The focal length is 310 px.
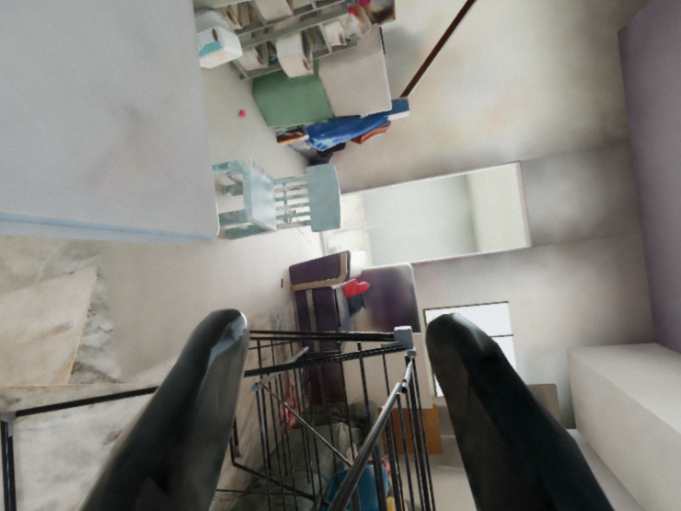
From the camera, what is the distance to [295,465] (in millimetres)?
1562

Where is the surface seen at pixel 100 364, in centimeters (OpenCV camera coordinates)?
(-73.9, 33.3, 95.8)

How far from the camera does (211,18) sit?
150.4cm

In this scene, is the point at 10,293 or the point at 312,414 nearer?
the point at 10,293

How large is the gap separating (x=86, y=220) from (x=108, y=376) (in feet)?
3.252

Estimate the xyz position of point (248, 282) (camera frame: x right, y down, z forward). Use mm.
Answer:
(-553, 156, 1848)

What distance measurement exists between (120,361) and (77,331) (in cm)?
17.3

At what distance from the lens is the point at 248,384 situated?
1715 mm

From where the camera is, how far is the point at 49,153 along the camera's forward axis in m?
0.223

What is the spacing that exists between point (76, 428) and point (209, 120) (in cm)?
146.9

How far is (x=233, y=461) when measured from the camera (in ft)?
4.599

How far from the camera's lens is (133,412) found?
104.3cm

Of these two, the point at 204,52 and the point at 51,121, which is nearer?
the point at 51,121

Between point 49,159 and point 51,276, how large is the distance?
87.9 centimetres

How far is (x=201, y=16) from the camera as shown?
1474mm

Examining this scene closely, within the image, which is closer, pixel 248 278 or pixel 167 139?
pixel 167 139

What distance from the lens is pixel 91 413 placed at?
2.999 feet
